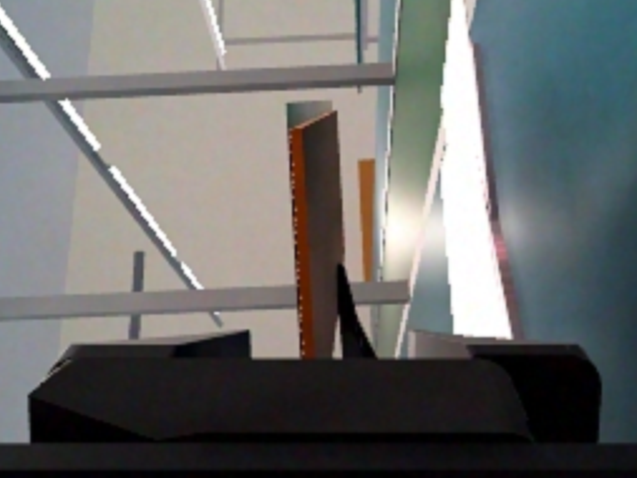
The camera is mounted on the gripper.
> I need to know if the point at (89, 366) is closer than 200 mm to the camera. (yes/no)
Yes
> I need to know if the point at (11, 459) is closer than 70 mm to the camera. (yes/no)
No
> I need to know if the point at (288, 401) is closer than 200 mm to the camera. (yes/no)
Yes
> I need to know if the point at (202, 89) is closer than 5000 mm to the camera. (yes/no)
Yes
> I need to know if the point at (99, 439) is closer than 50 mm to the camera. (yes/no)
No
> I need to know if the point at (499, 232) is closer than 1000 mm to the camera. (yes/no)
Yes
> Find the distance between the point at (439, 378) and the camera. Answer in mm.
About 123 mm
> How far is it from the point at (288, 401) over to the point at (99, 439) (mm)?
About 26 mm
